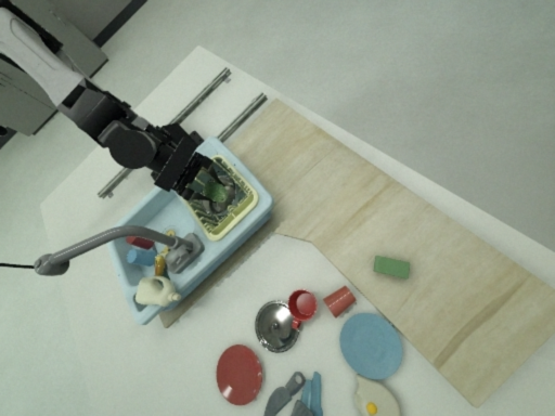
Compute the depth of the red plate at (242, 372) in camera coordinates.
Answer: approx. 18.9 inches
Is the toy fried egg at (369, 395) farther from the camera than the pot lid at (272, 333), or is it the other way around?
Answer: the pot lid
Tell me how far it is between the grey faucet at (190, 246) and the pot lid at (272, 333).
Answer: approx. 9.8 inches
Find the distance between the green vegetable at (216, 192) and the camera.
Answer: approx. 19.8 inches
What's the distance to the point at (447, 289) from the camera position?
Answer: approx. 16.0 inches
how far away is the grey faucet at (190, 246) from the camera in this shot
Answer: approx. 18.8 inches
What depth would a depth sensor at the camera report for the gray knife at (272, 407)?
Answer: approx. 17.5 inches
